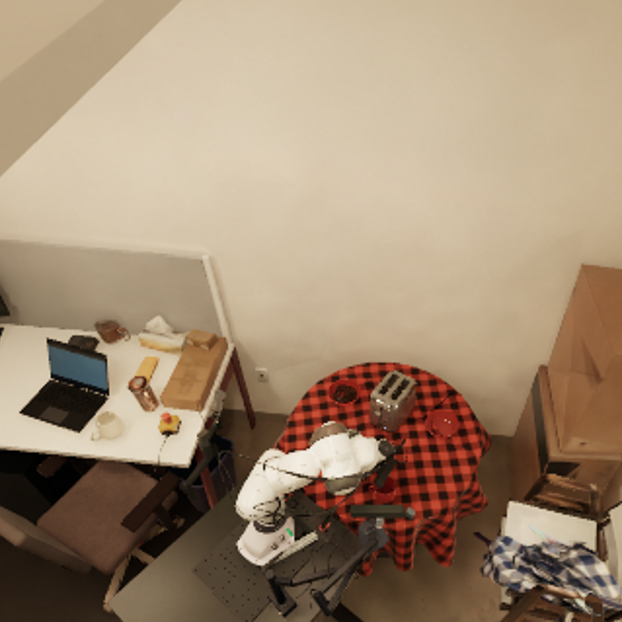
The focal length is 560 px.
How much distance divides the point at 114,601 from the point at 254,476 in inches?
28.91

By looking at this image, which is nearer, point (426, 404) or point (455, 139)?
point (455, 139)

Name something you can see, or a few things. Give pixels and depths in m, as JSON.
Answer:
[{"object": "blue checkered cloth", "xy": [521, 570], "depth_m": 2.096}, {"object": "office chair", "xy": [84, 527], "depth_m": 2.631}, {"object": "laptop", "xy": [73, 369], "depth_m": 2.919}]

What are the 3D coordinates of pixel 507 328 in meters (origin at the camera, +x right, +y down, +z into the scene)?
(0.961, 0.086, 2.658)

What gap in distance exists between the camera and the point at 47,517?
2.689 m

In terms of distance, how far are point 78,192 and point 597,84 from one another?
210.8 centimetres

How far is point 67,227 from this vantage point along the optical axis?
2.811m

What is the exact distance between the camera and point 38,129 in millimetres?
605

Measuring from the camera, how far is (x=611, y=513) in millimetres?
2240

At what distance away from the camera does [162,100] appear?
7.464 feet

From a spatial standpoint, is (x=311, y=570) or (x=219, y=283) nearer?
(x=311, y=570)

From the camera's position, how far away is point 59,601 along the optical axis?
2886mm

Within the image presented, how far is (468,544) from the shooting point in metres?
2.848

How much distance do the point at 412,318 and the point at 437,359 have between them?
31.7 centimetres

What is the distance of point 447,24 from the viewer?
6.138 feet

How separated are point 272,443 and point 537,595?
1.889 m

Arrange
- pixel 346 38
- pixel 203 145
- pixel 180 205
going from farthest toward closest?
pixel 180 205 > pixel 203 145 > pixel 346 38

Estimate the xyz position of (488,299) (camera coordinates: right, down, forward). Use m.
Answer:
(0.828, -0.053, 2.565)
